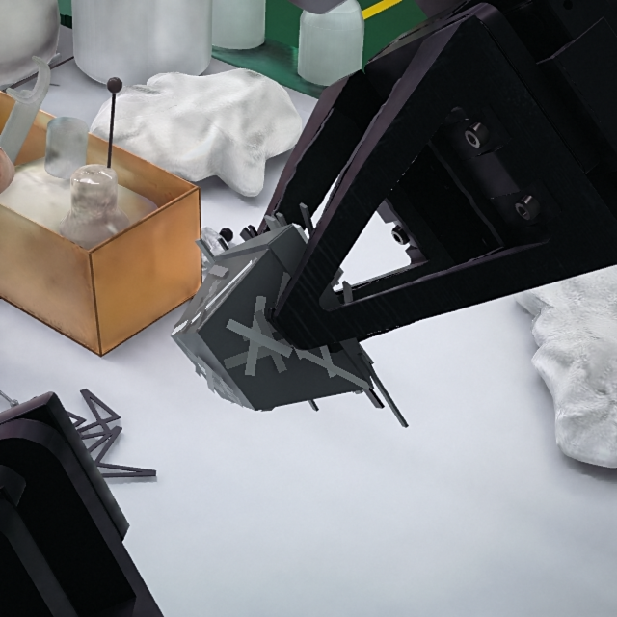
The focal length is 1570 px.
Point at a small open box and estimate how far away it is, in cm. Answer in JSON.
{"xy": [103, 294], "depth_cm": 58.9}
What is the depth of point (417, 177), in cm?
42.3
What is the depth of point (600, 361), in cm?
57.7
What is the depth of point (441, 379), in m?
0.597
